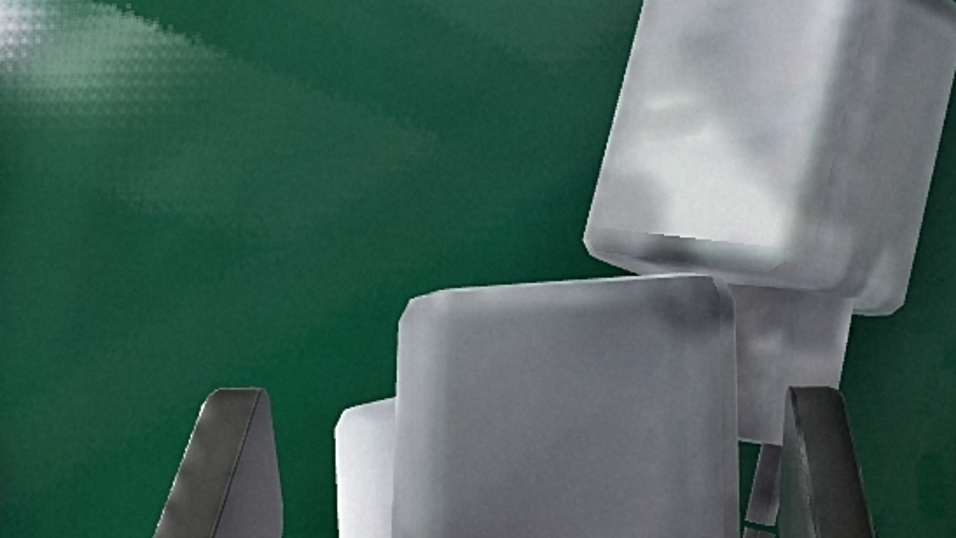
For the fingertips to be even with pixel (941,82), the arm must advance 4.1 cm.
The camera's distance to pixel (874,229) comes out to 18.7 cm.
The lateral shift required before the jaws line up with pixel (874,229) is 4.3 cm to the right.
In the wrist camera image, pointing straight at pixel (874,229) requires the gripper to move up.
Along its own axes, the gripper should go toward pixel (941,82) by 5.3 cm to the right and 2.5 cm up.
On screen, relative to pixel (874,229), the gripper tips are lower.
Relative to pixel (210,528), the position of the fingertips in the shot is higher.
